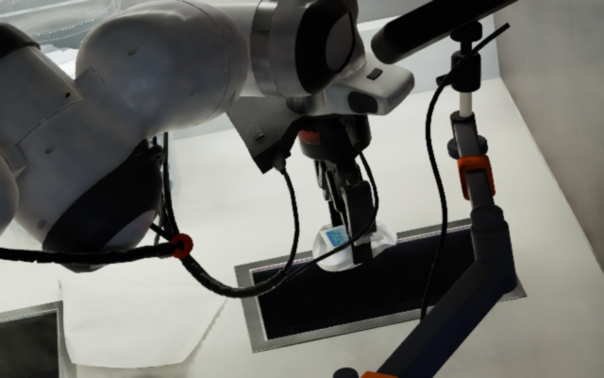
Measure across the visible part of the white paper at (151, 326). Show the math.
Physical size: about 15.4 cm
Edge pixels: (63, 321), (205, 330)
Size in the image = sqrt((205 - 63)^2 + (330 - 321)^2) = 142 px
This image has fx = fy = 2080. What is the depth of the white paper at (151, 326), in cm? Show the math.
Distance from the camera = focal length * physical size / size in the image = 2080 * 15.4 / 142 = 225.6 cm
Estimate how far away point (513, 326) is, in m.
2.096
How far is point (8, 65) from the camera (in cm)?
162.6
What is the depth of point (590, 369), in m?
2.006
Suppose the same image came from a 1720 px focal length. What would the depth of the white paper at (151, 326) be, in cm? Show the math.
Distance from the camera = focal length * physical size / size in the image = 1720 * 15.4 / 142 = 186.5 cm
